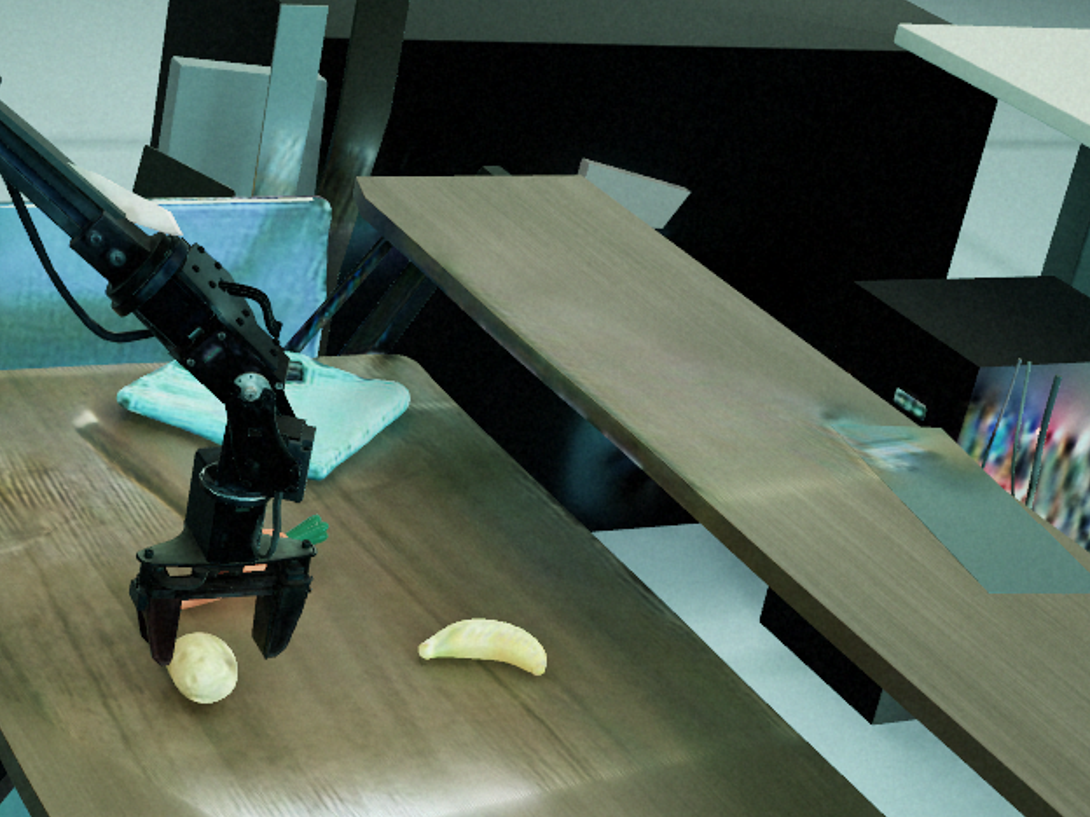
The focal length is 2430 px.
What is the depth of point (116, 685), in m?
1.325
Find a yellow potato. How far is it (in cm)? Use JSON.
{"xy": [201, 662], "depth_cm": 130.5}
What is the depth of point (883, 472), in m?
1.398
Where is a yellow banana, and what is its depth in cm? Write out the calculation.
Pixel: (514, 648)
Endpoints: (433, 635), (544, 652)
Size in the image = sqrt((544 - 433)**2 + (652 - 635)**2) = 112 px
Physical size ~ 6.5 cm
Distance from the camera = focal length * physical size / size in the image = 2430 * 6.5 / 112 = 141.0 cm
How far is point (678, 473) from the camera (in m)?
1.352
